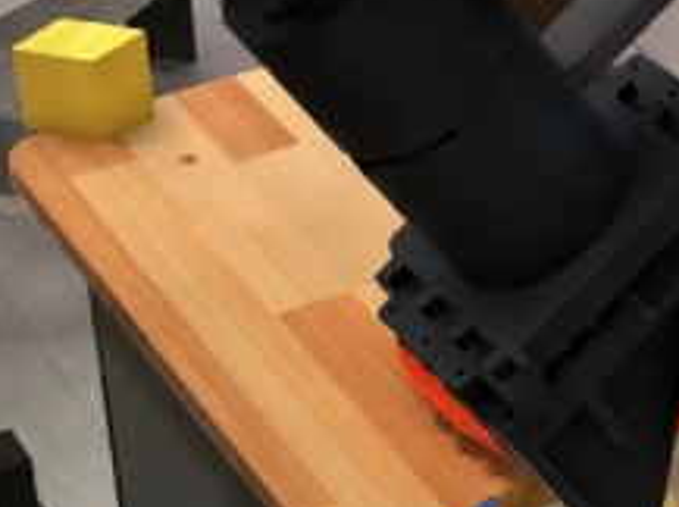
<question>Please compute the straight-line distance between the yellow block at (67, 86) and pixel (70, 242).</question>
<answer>roughly 8 cm</answer>
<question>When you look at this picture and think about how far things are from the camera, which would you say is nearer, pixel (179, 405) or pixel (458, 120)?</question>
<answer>pixel (458, 120)</answer>
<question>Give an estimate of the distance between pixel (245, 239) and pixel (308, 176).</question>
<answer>roughly 5 cm</answer>
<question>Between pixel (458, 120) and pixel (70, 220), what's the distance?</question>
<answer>roughly 48 cm</answer>
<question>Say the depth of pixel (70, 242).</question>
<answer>roughly 122 cm</answer>
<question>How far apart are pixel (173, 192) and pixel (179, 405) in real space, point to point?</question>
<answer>roughly 10 cm</answer>
